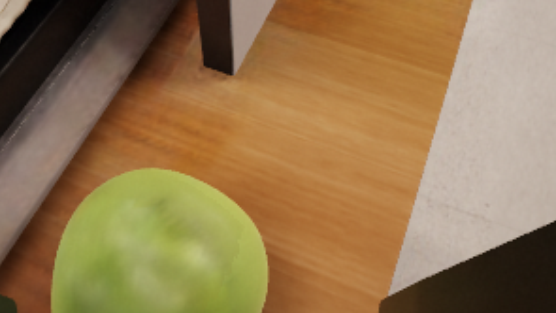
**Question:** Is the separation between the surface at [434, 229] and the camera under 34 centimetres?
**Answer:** No.

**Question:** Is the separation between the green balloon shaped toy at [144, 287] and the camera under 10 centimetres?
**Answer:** Yes.

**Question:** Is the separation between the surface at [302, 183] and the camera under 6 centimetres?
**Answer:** No.

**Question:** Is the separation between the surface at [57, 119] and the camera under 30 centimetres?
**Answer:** Yes.

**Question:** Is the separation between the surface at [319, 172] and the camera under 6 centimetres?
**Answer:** No.

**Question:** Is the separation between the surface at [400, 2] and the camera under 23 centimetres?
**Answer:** Yes.

